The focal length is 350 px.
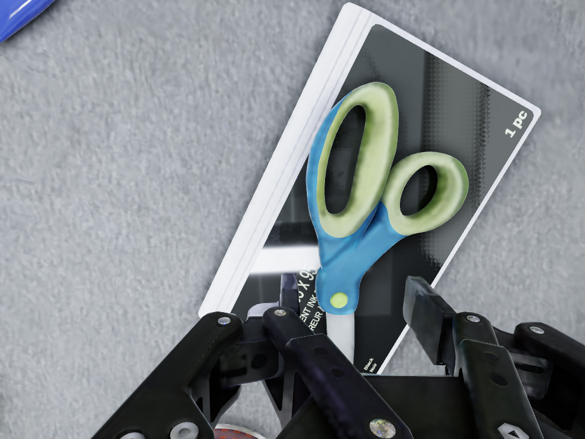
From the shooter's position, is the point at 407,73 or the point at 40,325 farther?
the point at 40,325

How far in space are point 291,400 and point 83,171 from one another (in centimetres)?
18.0

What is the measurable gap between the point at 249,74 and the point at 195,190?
0.242ft

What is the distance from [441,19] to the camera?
193 mm

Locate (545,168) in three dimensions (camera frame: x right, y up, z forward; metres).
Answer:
(0.152, 0.031, 0.212)

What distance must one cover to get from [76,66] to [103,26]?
0.086 ft

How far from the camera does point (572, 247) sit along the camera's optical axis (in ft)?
0.73

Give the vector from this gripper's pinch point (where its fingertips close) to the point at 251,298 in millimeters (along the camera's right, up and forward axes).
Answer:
(-52, -12, 37)

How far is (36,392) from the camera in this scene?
23.6 centimetres

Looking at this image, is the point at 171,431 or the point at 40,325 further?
the point at 40,325

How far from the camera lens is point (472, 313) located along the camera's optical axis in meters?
0.12

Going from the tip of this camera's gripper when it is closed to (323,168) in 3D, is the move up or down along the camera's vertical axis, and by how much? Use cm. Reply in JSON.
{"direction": "up", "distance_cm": 6.0}

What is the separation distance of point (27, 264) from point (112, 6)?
6.24 inches

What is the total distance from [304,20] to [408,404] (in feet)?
0.61

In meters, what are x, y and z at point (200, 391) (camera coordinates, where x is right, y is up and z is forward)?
(-0.024, -0.044, 0.090)

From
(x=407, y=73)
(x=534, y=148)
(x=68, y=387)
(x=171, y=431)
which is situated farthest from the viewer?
(x=68, y=387)

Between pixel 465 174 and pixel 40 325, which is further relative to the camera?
pixel 40 325

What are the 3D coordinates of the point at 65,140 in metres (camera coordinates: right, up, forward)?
(-0.130, 0.045, 0.201)

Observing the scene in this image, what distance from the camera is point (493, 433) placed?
69 mm

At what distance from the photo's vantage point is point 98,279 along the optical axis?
0.22 meters

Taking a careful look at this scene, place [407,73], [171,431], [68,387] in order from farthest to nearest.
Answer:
[68,387], [407,73], [171,431]

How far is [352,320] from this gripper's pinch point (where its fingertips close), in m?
0.04

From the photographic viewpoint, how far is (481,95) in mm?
185

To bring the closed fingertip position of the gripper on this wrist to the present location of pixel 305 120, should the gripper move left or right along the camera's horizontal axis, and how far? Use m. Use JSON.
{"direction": "left", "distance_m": 0.021}

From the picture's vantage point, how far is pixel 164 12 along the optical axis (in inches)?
7.42

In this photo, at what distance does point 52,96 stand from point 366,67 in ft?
0.56

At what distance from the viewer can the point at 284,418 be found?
10.2cm
